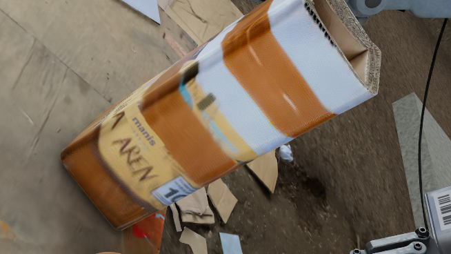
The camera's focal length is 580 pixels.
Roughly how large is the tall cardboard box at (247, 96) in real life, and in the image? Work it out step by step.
Real size ~ 29.9 cm
Opposite edges: (93, 203), (358, 21)
Size in pixels = sqrt((358 - 93)**2 + (203 - 21)**2) = 321 px
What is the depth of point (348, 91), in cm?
44.3
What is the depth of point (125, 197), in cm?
53.6
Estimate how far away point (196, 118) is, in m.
0.49
